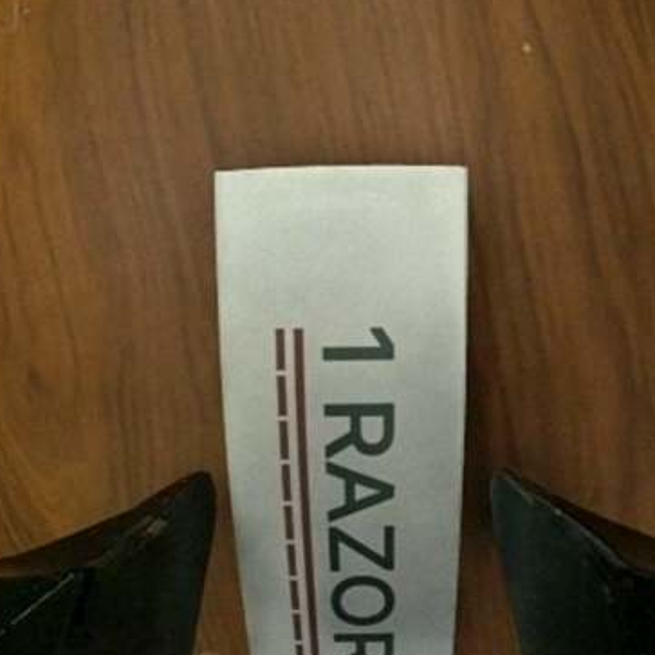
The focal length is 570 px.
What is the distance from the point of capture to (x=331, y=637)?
13.6 cm

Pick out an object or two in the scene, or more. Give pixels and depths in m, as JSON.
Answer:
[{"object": "white razor box", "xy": [356, 547], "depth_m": 0.132}]

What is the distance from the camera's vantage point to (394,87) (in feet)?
0.498

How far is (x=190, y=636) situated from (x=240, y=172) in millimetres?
107

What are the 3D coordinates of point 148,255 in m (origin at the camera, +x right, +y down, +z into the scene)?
(-0.052, -0.021, 0.161)

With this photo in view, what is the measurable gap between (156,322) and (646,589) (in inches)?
5.58

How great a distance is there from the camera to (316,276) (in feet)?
0.411

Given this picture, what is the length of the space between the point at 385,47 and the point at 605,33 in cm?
6.8

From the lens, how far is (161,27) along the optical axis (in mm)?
153

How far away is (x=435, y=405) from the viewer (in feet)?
0.417

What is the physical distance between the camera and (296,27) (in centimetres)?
15.1

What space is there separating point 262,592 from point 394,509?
4.1 centimetres

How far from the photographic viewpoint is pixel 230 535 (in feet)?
0.559

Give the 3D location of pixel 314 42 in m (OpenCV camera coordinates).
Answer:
(-0.005, -0.082, 0.151)

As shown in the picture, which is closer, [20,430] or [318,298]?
[318,298]

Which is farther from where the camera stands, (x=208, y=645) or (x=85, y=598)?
(x=208, y=645)

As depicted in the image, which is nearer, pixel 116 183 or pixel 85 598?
pixel 85 598

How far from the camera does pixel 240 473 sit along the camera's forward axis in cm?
13.2
